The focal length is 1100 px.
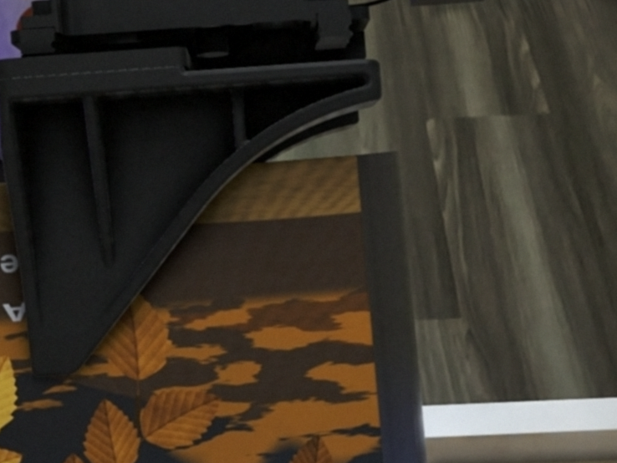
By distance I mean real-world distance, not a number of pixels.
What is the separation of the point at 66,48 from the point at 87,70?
0.086 ft

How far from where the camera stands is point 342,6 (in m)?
0.294

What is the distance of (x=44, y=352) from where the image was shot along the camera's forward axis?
0.991ft

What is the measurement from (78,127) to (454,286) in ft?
4.798

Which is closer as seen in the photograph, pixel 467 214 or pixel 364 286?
pixel 364 286

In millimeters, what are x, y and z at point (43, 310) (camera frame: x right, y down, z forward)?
(-72, 22, 301)

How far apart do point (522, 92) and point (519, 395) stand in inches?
29.00

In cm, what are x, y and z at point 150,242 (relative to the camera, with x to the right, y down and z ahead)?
(-4.3, 0.3, 30.1)

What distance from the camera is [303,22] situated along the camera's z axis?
340 millimetres

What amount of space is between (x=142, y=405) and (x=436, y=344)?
4.456 ft

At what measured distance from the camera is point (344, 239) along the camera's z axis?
310 mm

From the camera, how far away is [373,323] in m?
0.311

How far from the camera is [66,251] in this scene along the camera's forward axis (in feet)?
0.985

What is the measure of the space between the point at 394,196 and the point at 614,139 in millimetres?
1762

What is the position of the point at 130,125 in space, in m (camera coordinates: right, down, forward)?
(-0.048, -0.029, 0.299)

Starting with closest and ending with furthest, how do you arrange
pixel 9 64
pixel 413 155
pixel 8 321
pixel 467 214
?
1. pixel 9 64
2. pixel 8 321
3. pixel 467 214
4. pixel 413 155

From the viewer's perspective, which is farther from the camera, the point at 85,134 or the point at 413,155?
the point at 413,155

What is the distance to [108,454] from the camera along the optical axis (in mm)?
306

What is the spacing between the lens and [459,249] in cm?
178.7

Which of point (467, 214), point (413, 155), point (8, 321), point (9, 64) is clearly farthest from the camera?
point (413, 155)

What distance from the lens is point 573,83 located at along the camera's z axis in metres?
2.115

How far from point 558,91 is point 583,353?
65.6 cm
